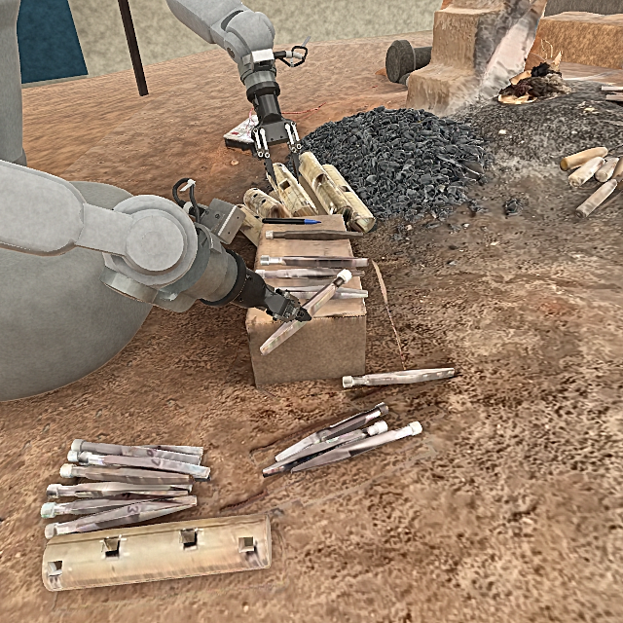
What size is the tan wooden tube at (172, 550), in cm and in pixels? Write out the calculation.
Real size ≈ 27.9 cm
Opposite edges: (41, 565), (271, 539)
Apparent size = √((271 - 41)² + (565 - 539)²) = 231 px
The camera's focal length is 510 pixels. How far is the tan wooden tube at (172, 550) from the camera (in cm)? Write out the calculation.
Depth = focal length · real size / apparent size = 510 · 27.9 / 231 = 61.6 cm
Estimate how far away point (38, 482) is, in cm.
78.7
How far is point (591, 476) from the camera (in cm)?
71.1
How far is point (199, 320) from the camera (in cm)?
112.1
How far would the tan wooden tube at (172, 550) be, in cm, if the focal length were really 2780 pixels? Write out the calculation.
Depth = focal length · real size / apparent size = 2780 · 27.9 / 231 = 335.8 cm
